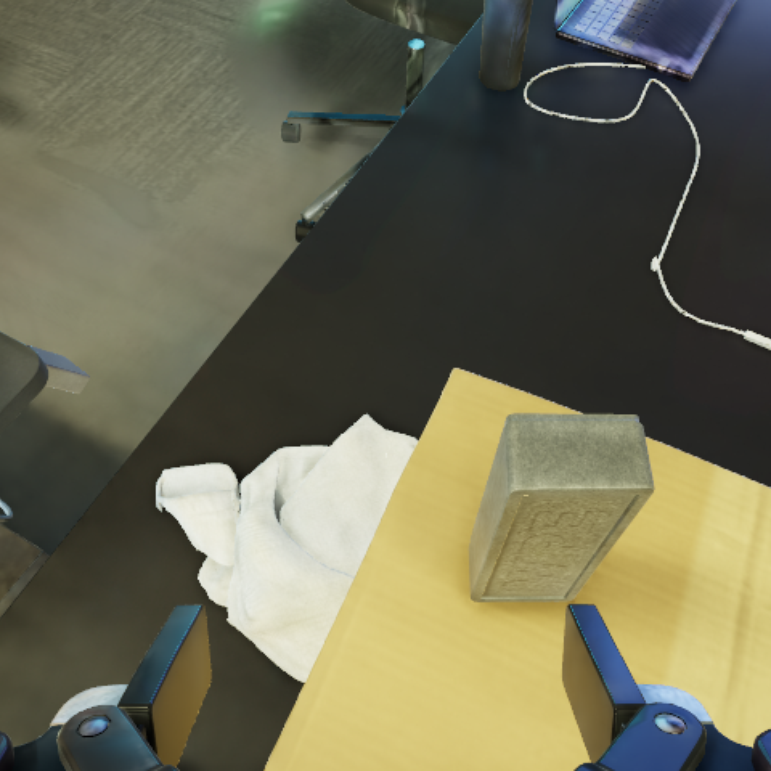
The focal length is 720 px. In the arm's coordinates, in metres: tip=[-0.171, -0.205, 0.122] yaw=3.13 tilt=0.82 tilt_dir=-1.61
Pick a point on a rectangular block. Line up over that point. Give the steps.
Rectangular block: pixel (532, 484)
Going straight down, the gripper lands at: (382, 705)
Offset right in the image: about 0.048 m
Offset up in the image: about 0.051 m
Image right, in the arm's axes = (cos(yaw), sin(yaw)) = (cos(3.13), sin(3.13)) = (-1.000, 0.012)
Image up, in the arm's axes = (-sin(yaw), cos(yaw)) = (-0.012, -1.000)
Move = offset right * image right + offset up * image up = 0.048 * (-1.000, 0.012) + 0.051 * (-0.012, -1.000) = (-0.049, -0.050) m
Target = tip + move = (-0.171, -0.205) + (-0.049, -0.050) = (-0.220, -0.255) m
Distance to move = sqrt((-0.049)^2 + (-0.050)^2) = 0.070 m
Lined up already (within 0.02 m)? 0.070 >= 0.02, so no
